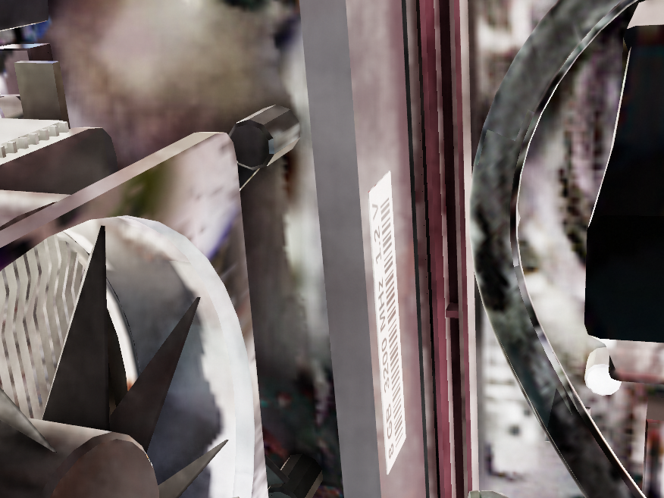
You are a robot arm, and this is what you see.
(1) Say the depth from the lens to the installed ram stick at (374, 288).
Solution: around 13.1 cm
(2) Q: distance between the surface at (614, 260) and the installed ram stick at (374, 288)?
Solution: around 4.0 cm
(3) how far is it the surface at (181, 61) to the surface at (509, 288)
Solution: around 7.7 cm
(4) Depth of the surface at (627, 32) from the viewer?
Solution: around 11.1 cm
